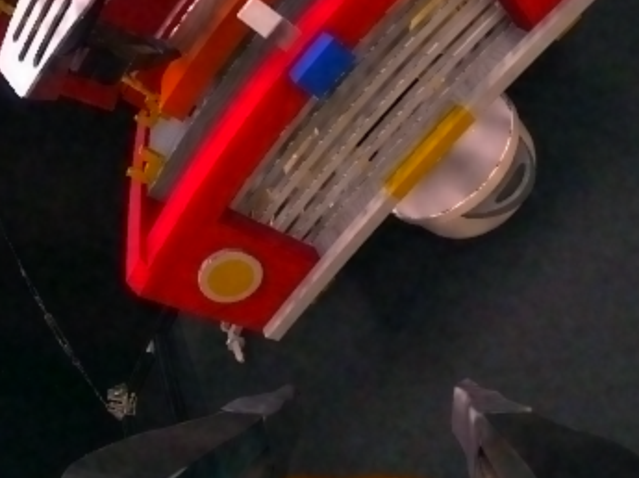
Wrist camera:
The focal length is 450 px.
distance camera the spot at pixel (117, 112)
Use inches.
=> 20.0 in.
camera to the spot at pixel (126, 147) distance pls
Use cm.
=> 53.4 cm.
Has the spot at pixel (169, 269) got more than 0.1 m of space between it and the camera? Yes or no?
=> Yes.
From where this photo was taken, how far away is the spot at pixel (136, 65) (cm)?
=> 25.1 cm.
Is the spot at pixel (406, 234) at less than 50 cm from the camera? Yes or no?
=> Yes.
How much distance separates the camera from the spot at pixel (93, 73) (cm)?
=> 22.5 cm.
